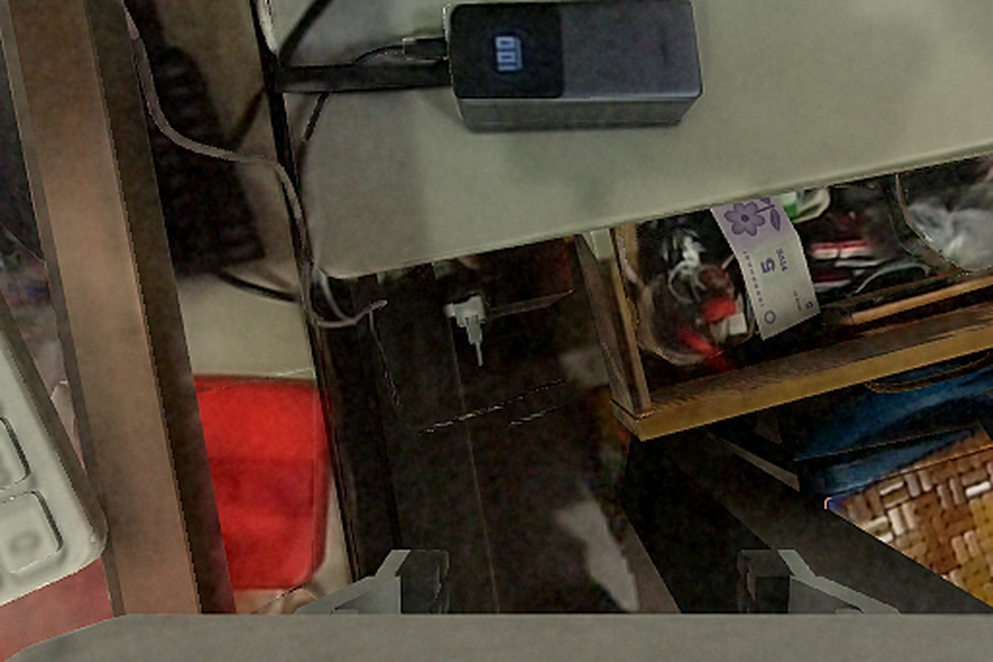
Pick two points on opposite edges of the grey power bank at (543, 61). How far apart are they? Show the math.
Actual size ~ 22.0 cm
Edge pixels: (277, 68), (698, 58)
Size in the image = sqrt((698 - 277)**2 + (68 - 58)**2) = 421 px
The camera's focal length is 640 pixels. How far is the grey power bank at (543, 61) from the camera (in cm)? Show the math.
Depth = focal length * actual size / size in the image = 640 * 22.0 / 421 = 33.4 cm
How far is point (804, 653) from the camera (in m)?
0.108
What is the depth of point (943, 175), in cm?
50.2
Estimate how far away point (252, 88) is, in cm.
38.8
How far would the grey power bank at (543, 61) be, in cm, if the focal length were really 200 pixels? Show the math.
Depth = focal length * actual size / size in the image = 200 * 22.0 / 421 = 10.5 cm
